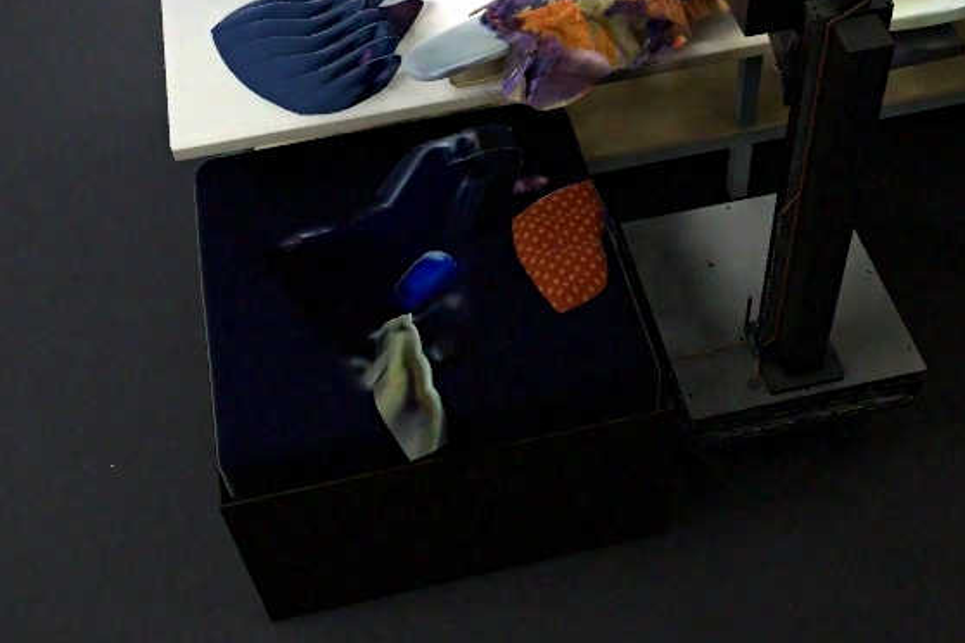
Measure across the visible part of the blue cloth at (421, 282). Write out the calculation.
Real size ~ 15.3 cm
Opposite edges: (399, 305), (449, 255)
Apparent size = sqrt((449 - 399)**2 + (305 - 255)**2) = 71 px
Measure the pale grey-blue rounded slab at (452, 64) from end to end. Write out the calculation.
Real size ~ 19.5 cm
Opposite edges: (417, 81), (501, 41)
Apparent size = sqrt((501 - 417)**2 + (81 - 41)**2) = 93 px
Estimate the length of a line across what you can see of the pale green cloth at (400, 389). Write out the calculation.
Real size ~ 11.5 cm
Opposite edges: (375, 398), (432, 380)
Apparent size = sqrt((432 - 375)**2 + (398 - 380)**2) = 60 px
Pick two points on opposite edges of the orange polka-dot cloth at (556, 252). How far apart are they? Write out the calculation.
Real size ~ 19.4 cm
Opposite edges: (524, 269), (603, 229)
Apparent size = sqrt((603 - 524)**2 + (269 - 229)**2) = 89 px
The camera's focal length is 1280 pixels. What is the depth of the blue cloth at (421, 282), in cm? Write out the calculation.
Distance = focal length * real size / apparent size = 1280 * 15.3 / 71 = 275.8 cm
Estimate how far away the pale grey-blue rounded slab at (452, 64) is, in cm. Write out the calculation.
Distance = focal length * real size / apparent size = 1280 * 19.5 / 93 = 268.4 cm
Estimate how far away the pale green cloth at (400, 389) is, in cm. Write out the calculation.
Distance = focal length * real size / apparent size = 1280 * 11.5 / 60 = 245.3 cm
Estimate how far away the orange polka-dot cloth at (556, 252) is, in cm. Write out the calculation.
Distance = focal length * real size / apparent size = 1280 * 19.4 / 89 = 279.0 cm
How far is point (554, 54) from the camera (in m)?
2.63
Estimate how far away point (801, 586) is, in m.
2.83
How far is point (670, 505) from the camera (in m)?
2.97
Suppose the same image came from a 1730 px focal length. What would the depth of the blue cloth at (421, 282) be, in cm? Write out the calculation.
Distance = focal length * real size / apparent size = 1730 * 15.3 / 71 = 372.8 cm
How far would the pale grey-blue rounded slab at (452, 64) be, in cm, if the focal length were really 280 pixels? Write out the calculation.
Distance = focal length * real size / apparent size = 280 * 19.5 / 93 = 58.7 cm
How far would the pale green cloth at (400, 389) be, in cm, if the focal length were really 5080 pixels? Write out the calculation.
Distance = focal length * real size / apparent size = 5080 * 11.5 / 60 = 973.7 cm
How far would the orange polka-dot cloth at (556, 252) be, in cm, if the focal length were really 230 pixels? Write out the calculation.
Distance = focal length * real size / apparent size = 230 * 19.4 / 89 = 50.1 cm
